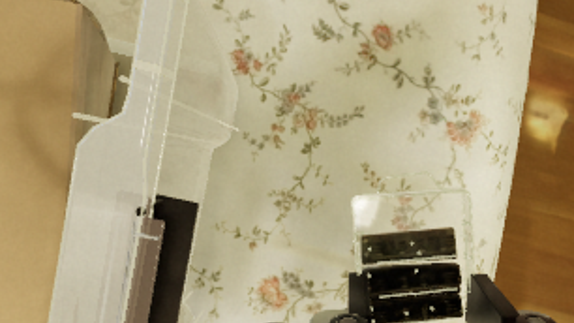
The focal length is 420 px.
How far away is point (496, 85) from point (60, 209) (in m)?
0.394

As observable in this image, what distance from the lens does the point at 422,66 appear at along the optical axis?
1.349 ft

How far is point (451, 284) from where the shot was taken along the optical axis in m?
0.150

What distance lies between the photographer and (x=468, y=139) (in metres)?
0.406

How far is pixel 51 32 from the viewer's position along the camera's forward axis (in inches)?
7.15

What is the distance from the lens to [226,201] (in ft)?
1.379

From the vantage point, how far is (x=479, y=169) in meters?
0.409

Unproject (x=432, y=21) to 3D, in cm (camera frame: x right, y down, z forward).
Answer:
(14.8, -13.7, 41.0)

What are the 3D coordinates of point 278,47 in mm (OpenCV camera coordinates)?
(-1, -107, 425)

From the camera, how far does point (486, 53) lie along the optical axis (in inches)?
16.10

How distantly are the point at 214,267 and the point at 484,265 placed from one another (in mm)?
282

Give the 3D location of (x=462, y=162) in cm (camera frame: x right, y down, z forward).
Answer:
(18.3, 0.1, 40.6)

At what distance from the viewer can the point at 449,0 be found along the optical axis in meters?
0.410

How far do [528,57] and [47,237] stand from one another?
0.484 meters

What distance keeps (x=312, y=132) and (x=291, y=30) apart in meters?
0.097

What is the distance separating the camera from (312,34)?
42.0 cm
